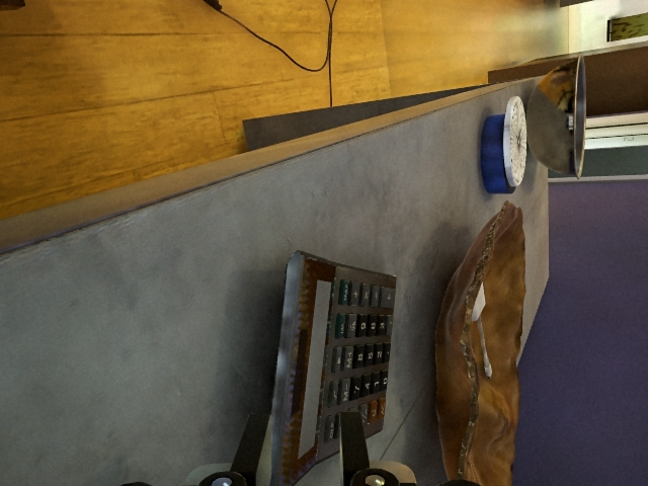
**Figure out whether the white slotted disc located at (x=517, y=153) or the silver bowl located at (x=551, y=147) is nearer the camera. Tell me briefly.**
The white slotted disc is closer.

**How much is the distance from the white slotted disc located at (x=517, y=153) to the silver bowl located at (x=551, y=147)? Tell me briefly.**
~22.1 cm

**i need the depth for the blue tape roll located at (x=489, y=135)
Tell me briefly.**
Somewhere near 52.2 cm.

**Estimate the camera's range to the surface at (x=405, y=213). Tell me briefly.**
I'd estimate 35.1 cm.

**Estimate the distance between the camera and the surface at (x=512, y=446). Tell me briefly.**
Roughly 51.2 cm.

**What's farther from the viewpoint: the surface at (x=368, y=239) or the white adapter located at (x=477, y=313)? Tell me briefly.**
My answer is the white adapter located at (x=477, y=313).

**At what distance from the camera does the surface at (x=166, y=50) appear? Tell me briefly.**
Close to 108.0 cm.

